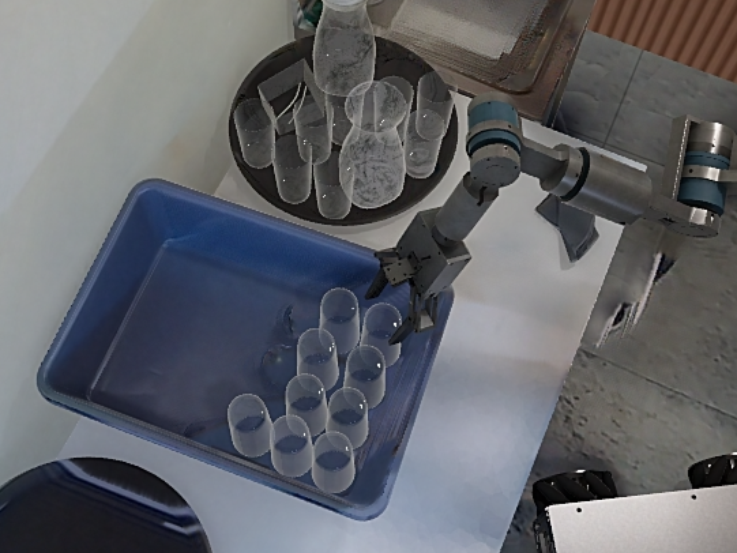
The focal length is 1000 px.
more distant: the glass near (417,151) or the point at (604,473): The point at (604,473)
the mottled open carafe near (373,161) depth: 5.0 ft
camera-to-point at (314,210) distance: 5.3 ft
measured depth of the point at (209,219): 5.0 ft
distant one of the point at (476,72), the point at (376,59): The point at (476,72)
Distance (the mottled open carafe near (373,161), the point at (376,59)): 1.0 ft
